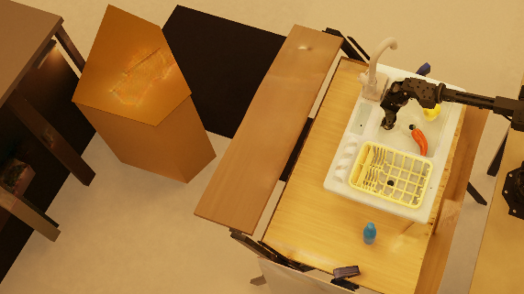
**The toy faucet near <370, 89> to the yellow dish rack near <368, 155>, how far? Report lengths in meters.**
Around 0.18 m, point to point.

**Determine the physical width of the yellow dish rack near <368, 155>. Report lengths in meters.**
Around 0.18 m across.

